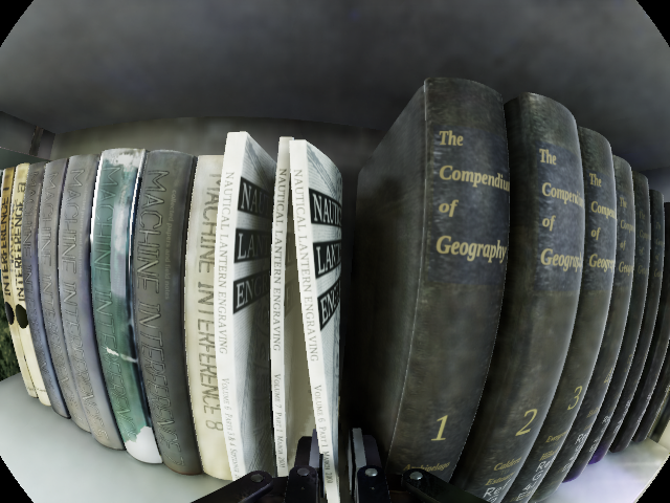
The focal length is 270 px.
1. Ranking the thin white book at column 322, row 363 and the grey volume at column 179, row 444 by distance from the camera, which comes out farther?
The grey volume
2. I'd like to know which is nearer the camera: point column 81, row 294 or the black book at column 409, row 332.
The black book at column 409, row 332
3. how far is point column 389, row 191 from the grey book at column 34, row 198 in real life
30.8 cm
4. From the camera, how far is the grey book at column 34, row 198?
13.1 cm
